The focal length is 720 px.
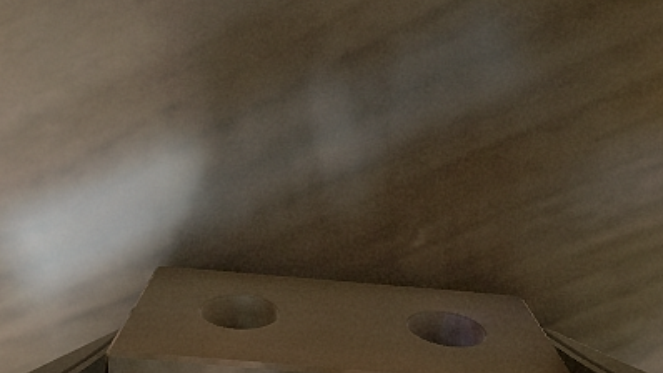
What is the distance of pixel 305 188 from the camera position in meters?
0.12

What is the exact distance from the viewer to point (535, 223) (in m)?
0.12

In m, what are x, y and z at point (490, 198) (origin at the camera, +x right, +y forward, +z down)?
(0.026, 0.117, 0.002)

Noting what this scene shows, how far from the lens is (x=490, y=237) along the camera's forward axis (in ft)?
0.39

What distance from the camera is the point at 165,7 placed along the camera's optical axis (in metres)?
0.11

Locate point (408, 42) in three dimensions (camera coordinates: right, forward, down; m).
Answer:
(0.012, 0.111, -0.022)

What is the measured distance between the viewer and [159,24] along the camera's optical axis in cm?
11.0

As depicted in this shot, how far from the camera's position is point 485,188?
117 mm

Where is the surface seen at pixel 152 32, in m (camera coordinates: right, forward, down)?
(-0.027, 0.110, -0.024)

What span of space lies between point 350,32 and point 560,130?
0.120ft

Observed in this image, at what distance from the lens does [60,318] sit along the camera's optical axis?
12.2 centimetres

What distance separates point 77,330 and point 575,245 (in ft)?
0.28

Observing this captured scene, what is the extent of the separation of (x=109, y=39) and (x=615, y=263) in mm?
89

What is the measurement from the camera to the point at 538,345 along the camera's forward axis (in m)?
0.10

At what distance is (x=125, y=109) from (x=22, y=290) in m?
0.04

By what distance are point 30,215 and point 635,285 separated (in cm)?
10.0

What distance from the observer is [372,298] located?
0.373 ft
